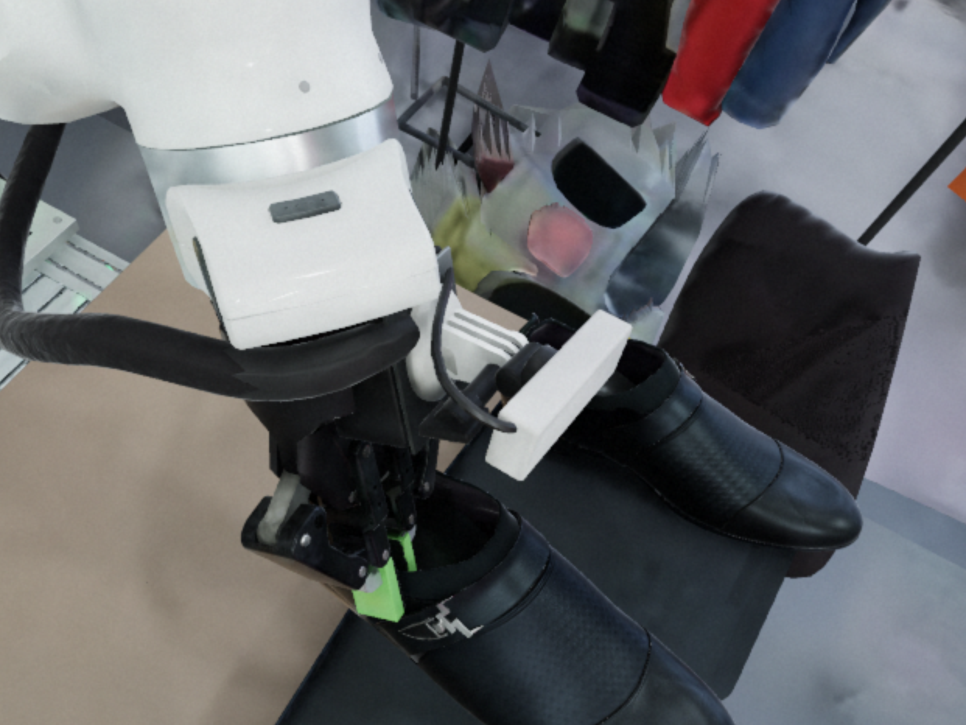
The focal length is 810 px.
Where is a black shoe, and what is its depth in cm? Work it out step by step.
Location: (750, 472)
Edges: (689, 521), (741, 420)
Size in the image = √((741 − 689)² + (521 − 420)²) = 114 px
True size ≈ 8.1 cm
Distance from the camera = focal length × true size ÷ size in the image = 810 × 8.1 ÷ 114 = 57.6 cm
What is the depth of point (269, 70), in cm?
23.2
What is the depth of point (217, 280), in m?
0.220
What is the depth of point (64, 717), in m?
0.559
